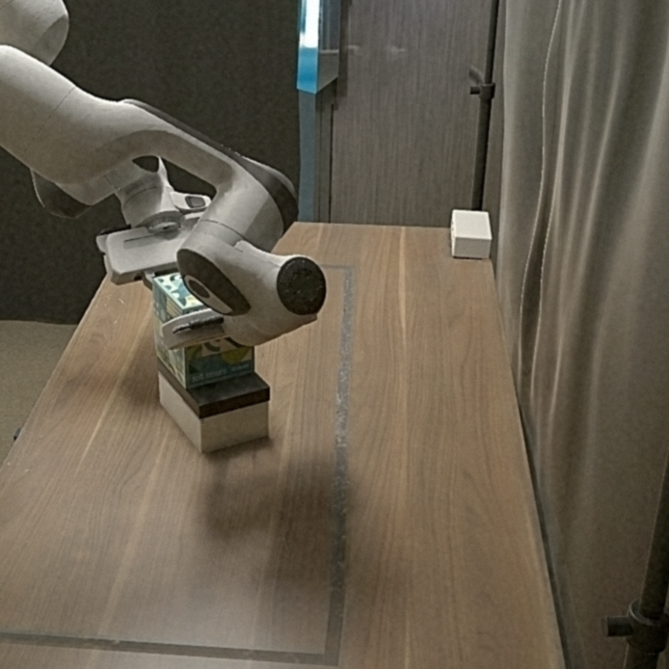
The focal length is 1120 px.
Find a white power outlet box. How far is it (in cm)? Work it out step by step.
Pixel: (474, 234)
Endpoints: (451, 235), (491, 235)
Span in pixels = 491 - 451 = 40 px
Real span ≈ 8.0 cm
Depth = focal length · real span / span in pixels = 1120 · 8.0 / 40 = 224.0 cm
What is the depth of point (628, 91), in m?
1.115
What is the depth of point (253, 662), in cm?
123.7
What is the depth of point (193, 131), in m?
1.355
